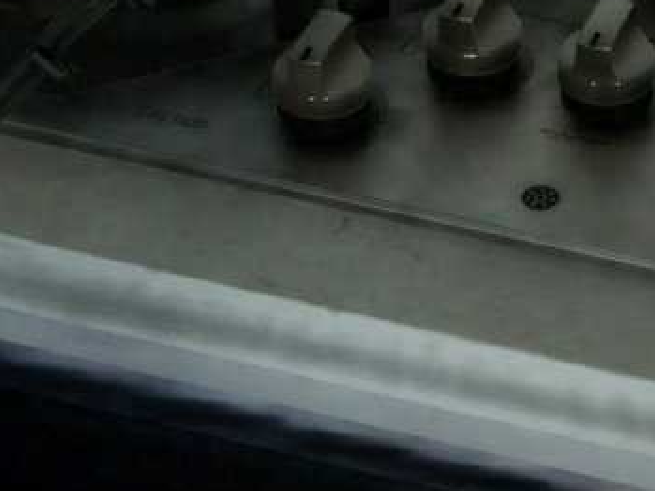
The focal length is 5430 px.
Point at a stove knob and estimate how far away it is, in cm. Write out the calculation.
Pixel: (319, 72)
Opposite edges: (321, 9), (321, 118)
Size in pixels = 118 − 9 = 109 px
True size ≈ 4.8 cm
Depth = focal length × true size ÷ size in pixels = 5430 × 4.8 ÷ 109 = 239.1 cm
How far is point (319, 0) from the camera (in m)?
2.382
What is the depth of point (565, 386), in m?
2.193
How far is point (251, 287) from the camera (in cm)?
223.2
